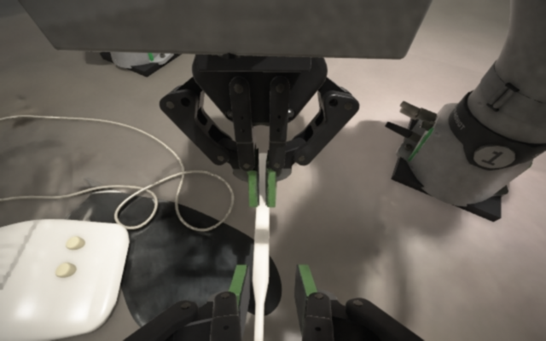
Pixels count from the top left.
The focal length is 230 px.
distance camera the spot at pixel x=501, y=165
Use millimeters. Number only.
317

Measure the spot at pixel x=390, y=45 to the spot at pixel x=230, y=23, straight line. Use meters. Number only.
0.034

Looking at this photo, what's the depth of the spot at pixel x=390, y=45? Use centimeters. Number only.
5.0

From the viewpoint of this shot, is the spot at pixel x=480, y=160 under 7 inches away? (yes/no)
no

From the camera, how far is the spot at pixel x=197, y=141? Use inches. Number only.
6.4

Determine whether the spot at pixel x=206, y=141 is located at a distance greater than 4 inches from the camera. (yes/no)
yes

